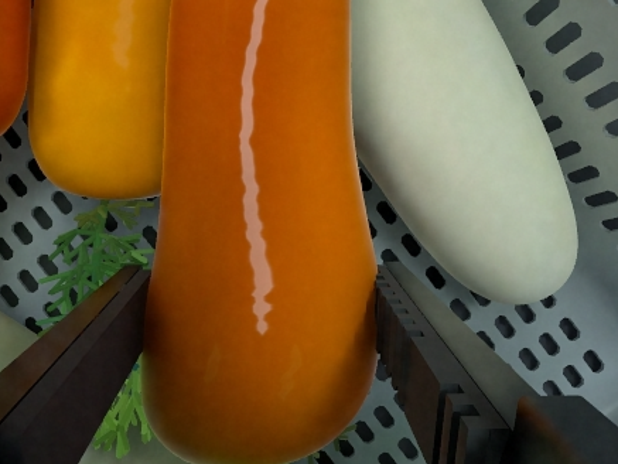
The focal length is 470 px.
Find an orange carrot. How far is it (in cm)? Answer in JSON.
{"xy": [272, 143], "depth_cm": 7.5}
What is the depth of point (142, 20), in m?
0.090
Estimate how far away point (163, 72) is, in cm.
9.5
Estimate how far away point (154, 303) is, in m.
0.084
